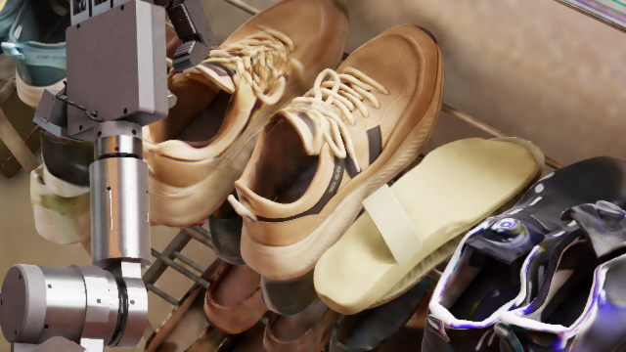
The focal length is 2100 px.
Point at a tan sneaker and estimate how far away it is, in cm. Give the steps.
Pixel: (302, 209)
Edge pixels: (240, 249), (434, 37)
Apparent size = sqrt((434 - 240)**2 + (249 - 37)**2) = 287 px
Actual size ~ 28.4 cm
Distance from the camera = focal length * actual size / apparent size = 2100 * 28.4 / 287 = 207.8 cm
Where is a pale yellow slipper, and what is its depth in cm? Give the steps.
Pixel: (464, 176)
Edge pixels: (315, 292), (511, 143)
Apparent size = sqrt((511 - 315)**2 + (292 - 143)**2) = 246 px
Actual size ~ 23.7 cm
Distance from the camera = focal length * actual size / apparent size = 2100 * 23.7 / 246 = 202.3 cm
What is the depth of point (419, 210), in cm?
197.4
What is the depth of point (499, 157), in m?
1.998
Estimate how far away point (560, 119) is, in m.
2.073
